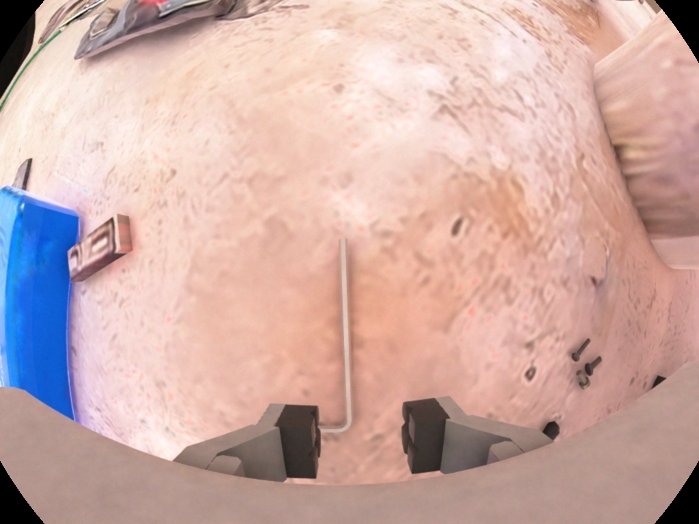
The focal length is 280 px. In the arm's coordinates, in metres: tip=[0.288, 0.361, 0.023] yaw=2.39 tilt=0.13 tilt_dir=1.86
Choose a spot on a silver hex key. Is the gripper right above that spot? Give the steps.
Silver hex key: at (334, 428)
Where the gripper would land: (344, 367)
Offset right in the picture ≈ -0.007 m
Offset up in the picture ≈ -0.034 m
Picture right, in the arm's axes = (cos(yaw), sin(yaw)) = (cos(2.39), sin(2.39)) = (-0.731, 0.683)
Picture up, in the arm's axes = (-sin(yaw), cos(yaw)) = (-0.683, -0.731)
Move = offset right × picture right + offset up × picture up = -0.007 × (-0.731, 0.683) + (-0.034) × (-0.683, -0.731) = (0.028, 0.020) m
Goal = tip + move = (0.288, 0.361) + (0.028, 0.020) = (0.316, 0.381) m
Distance to move = √(0.028² + 0.020²) = 0.034 m
Lined up (within 0.02 m)? 0.034 ≥ 0.02, so no
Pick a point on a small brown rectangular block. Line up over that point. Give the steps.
Small brown rectangular block: at (118, 239)
Where the gripper would land: (344, 367)
Offset right in the picture ≈ -0.136 m
Offset up in the picture ≈ 0.069 m
Picture right, in the arm's axes = (cos(yaw), sin(yaw)) = (cos(2.39), sin(2.39)) = (-0.731, 0.683)
Picture up, in the arm's axes = (-sin(yaw), cos(yaw)) = (-0.683, -0.731)
Move = offset right × picture right + offset up × picture up = -0.136 × (-0.731, 0.683) + 0.069 × (-0.683, -0.731) = (0.052, -0.143) m
Goal = tip + move = (0.288, 0.361) + (0.052, -0.143) = (0.340, 0.218) m
Distance to move = √(0.052² + (-0.143)²) = 0.152 m
Lined up already (within 0.02 m)? 0.152 ≥ 0.02, so no
